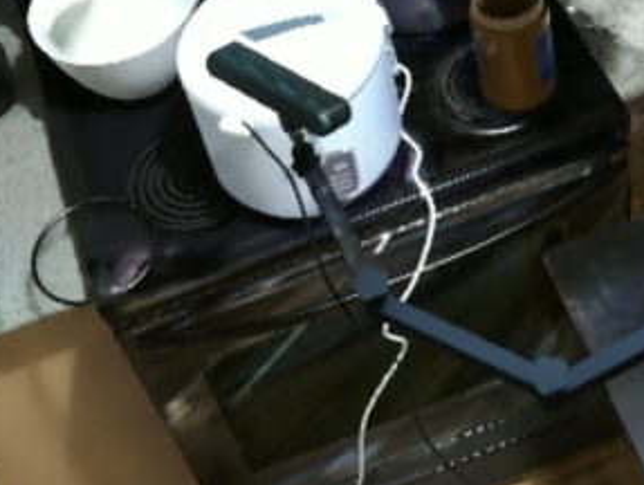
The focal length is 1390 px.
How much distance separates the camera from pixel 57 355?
2.054 m

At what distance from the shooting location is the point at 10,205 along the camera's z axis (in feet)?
6.684

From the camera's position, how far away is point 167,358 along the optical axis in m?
1.939

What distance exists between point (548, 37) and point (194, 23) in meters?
0.461

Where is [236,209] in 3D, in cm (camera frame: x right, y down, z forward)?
(-11.5, -4.5, 188.9)

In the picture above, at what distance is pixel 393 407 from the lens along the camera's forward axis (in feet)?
7.326

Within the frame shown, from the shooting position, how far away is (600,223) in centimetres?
201.9

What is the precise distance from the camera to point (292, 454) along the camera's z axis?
2.246 metres

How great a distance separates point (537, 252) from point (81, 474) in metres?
0.844

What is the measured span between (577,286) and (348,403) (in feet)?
1.722

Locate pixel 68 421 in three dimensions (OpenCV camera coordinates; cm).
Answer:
(-39.1, 27.3, 218.7)

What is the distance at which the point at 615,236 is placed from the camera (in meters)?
1.817

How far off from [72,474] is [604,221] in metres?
0.957

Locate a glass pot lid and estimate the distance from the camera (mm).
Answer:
(95, 252), 1860 mm

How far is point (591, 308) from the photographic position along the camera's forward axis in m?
1.762
